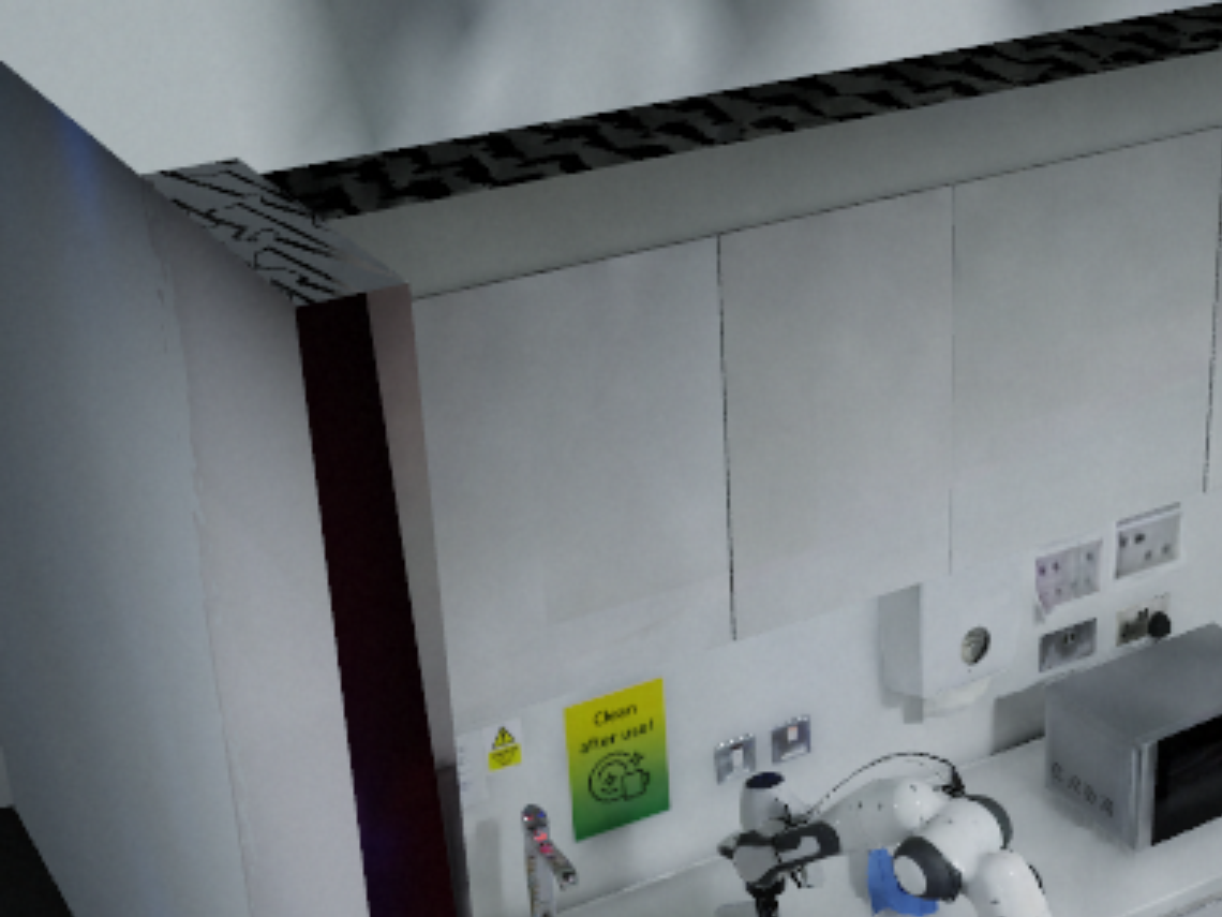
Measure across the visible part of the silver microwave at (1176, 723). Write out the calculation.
True size ≈ 36.6 cm
Opposite edges: (1147, 647), (1212, 819)
Apparent size = √((1212 - 1147)² + (819 - 647)²) = 184 px
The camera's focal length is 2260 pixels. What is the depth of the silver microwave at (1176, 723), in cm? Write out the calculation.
Depth = focal length × true size / apparent size = 2260 × 36.6 / 184 = 449.5 cm
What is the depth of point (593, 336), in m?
3.47
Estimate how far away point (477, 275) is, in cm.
334.2
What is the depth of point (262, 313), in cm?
301.7
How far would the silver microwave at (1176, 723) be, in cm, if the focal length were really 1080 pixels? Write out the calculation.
Depth = focal length × true size / apparent size = 1080 × 36.6 / 184 = 214.8 cm
